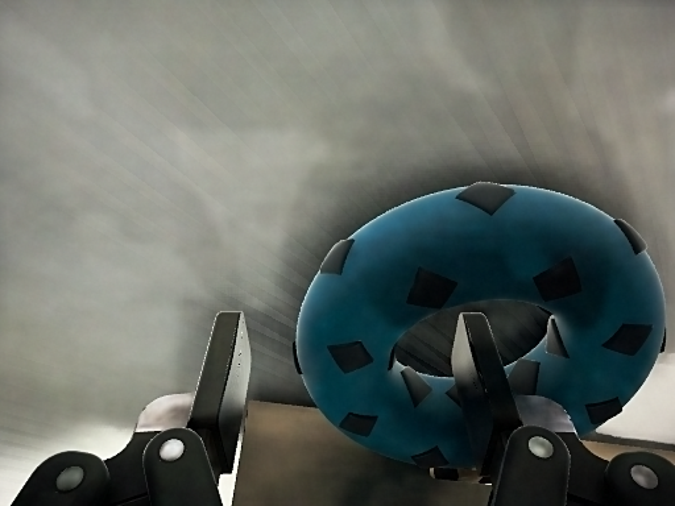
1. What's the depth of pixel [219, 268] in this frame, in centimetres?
14.5
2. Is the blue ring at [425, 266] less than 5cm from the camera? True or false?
false
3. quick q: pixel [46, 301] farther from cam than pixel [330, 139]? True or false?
true
